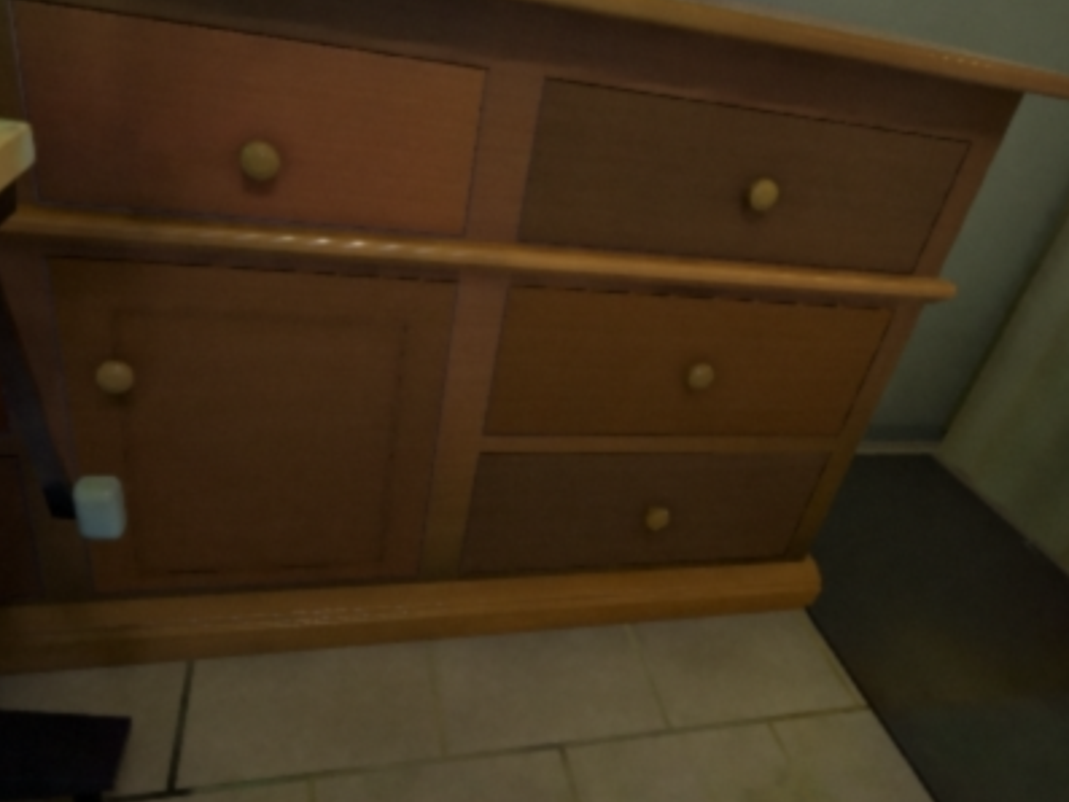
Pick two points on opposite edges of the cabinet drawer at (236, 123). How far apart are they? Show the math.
Actual size ≈ 17.2 cm
Endpoints: (224, 214), (249, 32)
Size in pixels = sqrt((249 - 224)^2 + (214 - 32)^2) = 184 px
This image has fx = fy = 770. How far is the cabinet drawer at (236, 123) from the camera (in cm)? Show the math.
Distance from the camera = focal length * actual size / size in pixels = 770 * 17.2 / 184 = 72.0 cm
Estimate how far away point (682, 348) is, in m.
0.99
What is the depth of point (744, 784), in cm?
100.7
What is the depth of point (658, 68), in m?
0.80
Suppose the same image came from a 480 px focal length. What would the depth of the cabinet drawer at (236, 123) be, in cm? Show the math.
Distance from the camera = focal length * actual size / size in pixels = 480 * 17.2 / 184 = 44.9 cm
